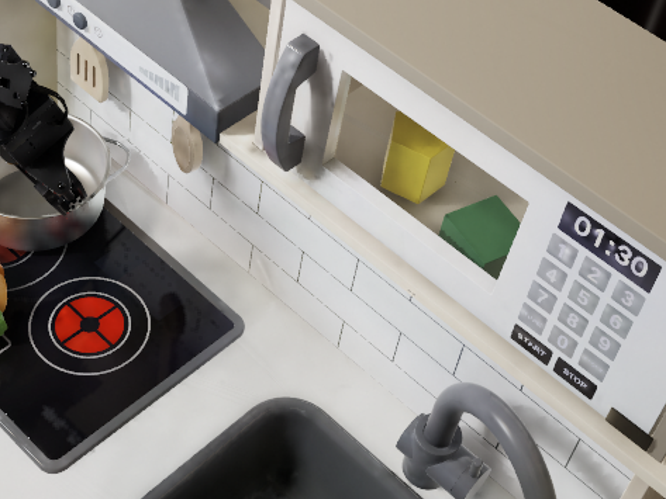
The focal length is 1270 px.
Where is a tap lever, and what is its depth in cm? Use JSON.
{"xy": [473, 485], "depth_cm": 87.0}
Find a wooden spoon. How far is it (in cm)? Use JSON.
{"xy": [183, 138], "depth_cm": 96.0}
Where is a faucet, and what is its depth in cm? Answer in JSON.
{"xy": [449, 463], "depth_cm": 87.7}
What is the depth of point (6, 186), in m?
1.049
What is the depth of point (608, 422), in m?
0.646
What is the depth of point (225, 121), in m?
0.759
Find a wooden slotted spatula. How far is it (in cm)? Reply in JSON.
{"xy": [82, 70], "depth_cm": 101.3}
